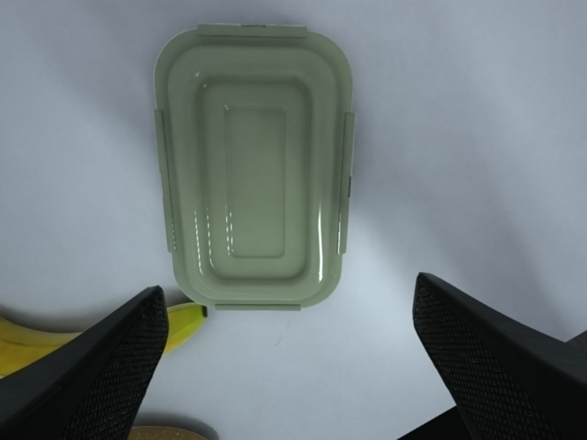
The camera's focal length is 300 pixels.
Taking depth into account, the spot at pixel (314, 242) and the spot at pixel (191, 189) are 73 mm apart.
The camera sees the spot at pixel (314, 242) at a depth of 168 mm.
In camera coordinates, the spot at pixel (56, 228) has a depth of 221 mm.
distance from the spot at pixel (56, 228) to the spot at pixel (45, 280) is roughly 46 mm
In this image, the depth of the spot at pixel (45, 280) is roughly 232 mm.
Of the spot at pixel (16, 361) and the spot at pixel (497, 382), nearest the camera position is the spot at pixel (497, 382).
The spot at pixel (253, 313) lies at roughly 243 mm from the camera.
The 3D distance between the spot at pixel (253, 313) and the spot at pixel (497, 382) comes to 191 mm.
